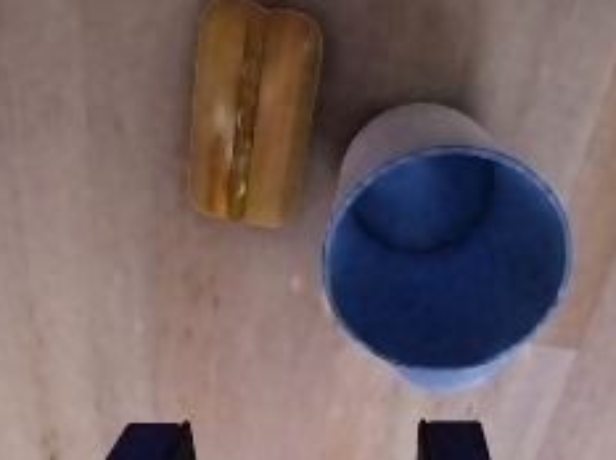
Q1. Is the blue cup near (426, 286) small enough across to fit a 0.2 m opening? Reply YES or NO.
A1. YES

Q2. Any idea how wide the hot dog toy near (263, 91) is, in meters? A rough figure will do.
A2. roughly 0.05 m

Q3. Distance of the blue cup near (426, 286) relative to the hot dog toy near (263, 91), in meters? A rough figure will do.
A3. roughly 0.11 m

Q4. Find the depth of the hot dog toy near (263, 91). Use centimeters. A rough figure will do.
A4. roughly 22 cm

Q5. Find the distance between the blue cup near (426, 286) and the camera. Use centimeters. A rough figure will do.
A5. roughly 24 cm

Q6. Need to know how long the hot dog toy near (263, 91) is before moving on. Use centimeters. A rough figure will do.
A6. roughly 9 cm

